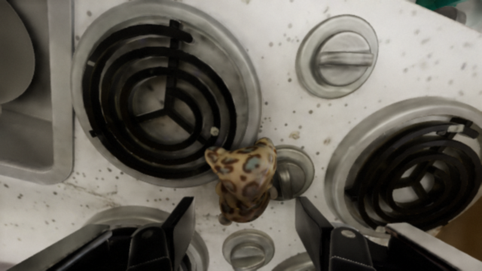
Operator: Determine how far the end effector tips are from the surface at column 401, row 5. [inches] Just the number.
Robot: 6.5
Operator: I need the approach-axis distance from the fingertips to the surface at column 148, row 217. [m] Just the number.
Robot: 0.040
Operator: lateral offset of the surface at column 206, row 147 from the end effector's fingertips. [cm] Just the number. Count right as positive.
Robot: -2.7
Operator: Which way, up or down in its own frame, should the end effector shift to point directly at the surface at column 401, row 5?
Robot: up
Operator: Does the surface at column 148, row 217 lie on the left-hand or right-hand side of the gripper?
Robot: left
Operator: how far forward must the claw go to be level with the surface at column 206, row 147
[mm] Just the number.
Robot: 12
